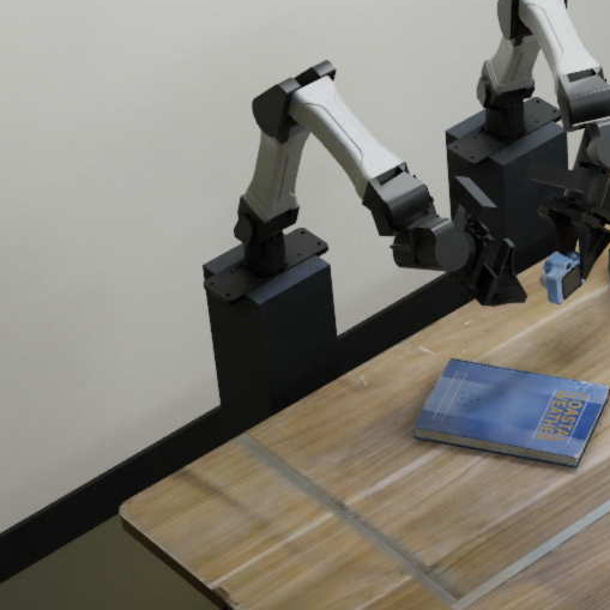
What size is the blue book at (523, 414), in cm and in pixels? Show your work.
Actual span ≈ 24.7 cm
Edges: (429, 397), (595, 427)
Span in pixels = √((595 - 429)² + (427 - 397)²) = 169 px
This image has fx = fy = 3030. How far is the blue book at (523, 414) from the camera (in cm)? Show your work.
Depth = focal length × actual span / span in pixels = 3030 × 24.7 / 169 = 442.8 cm
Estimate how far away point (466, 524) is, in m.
4.161
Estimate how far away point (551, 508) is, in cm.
417.7
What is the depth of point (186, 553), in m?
4.144
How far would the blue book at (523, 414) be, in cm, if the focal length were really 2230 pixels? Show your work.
Depth = focal length × actual span / span in pixels = 2230 × 24.7 / 169 = 325.9 cm
